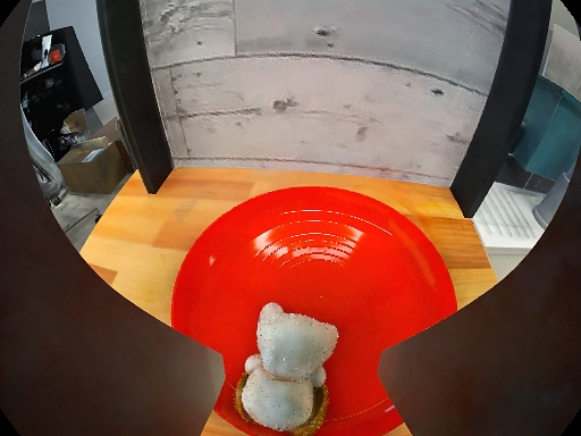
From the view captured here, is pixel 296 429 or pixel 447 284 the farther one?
pixel 447 284

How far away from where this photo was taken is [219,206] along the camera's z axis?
21.2 centimetres

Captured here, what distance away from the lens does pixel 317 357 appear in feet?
0.302

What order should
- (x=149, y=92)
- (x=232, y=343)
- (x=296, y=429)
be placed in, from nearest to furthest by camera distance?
(x=296, y=429)
(x=232, y=343)
(x=149, y=92)

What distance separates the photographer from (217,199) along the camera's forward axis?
218mm

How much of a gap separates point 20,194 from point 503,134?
0.843 ft

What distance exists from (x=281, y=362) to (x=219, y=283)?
8.3 cm

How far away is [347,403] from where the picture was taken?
0.103 m

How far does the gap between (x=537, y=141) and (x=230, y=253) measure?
35.5cm

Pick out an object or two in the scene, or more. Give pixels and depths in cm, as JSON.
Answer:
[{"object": "white plush toy", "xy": [281, 383], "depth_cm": 8.9}]

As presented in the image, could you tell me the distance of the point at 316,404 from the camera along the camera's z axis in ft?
0.282

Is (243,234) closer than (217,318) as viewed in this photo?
No

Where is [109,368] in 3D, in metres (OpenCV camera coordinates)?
(-0.027, 0.022, 0.023)

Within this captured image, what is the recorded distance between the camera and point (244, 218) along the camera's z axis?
0.610 feet

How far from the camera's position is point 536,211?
20.2 cm

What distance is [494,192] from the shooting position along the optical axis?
23.8 centimetres

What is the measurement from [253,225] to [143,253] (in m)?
0.098

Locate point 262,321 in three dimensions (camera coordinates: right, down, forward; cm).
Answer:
(-1.4, 5.2, 11.2)
